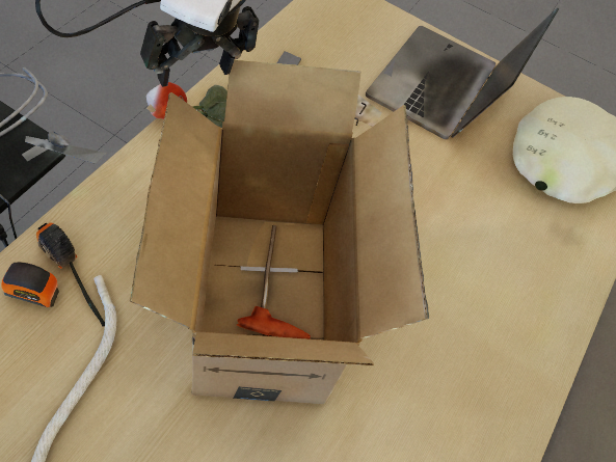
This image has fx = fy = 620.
The camera sees the white rope at column 44, row 444 at a depth of thirty-five inches.
Depth comparison of the orange measuring tape at column 16, row 278 and the laptop at column 443, row 81: the farther is the laptop.
The distance between the lens and the brown box at column 338, row 248 is thirty-nine inches.
